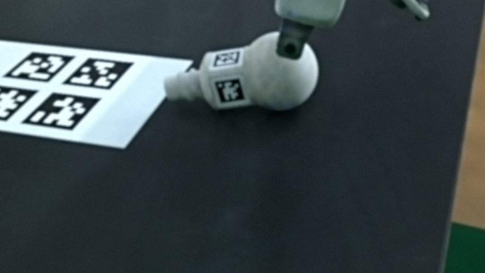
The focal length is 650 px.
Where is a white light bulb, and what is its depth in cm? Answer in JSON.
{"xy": [259, 65], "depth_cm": 47.0}
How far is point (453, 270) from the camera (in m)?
1.326
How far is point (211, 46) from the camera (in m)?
0.596
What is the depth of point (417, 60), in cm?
55.6
